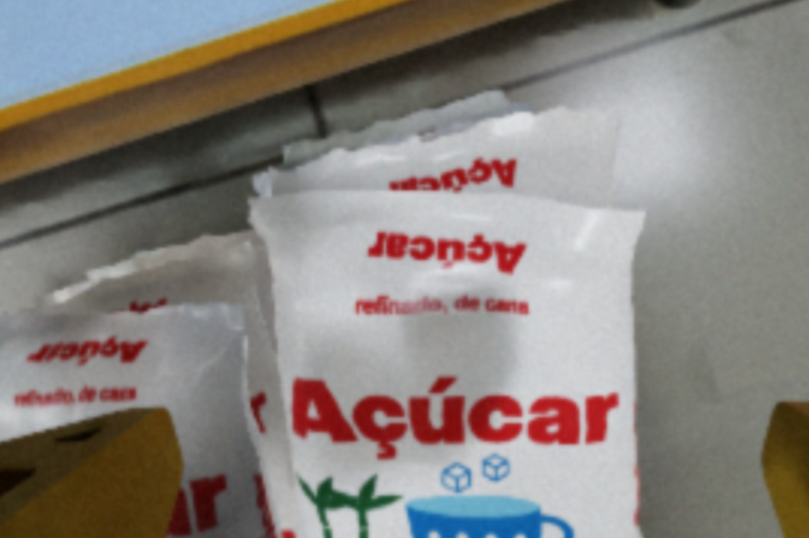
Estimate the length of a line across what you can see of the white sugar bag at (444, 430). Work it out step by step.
Real size ≈ 13.7 cm
Edge pixels: (286, 430), (633, 430)
Size in the image = 633 - 286 = 347 px
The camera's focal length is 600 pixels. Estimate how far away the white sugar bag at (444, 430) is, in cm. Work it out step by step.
Distance = focal length * real size / size in the image = 600 * 13.7 / 347 = 23.7 cm
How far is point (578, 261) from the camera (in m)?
0.223
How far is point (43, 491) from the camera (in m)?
0.064
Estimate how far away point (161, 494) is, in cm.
8.9
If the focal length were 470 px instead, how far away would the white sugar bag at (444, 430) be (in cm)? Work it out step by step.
Distance = focal length * real size / size in the image = 470 * 13.7 / 347 = 18.6 cm
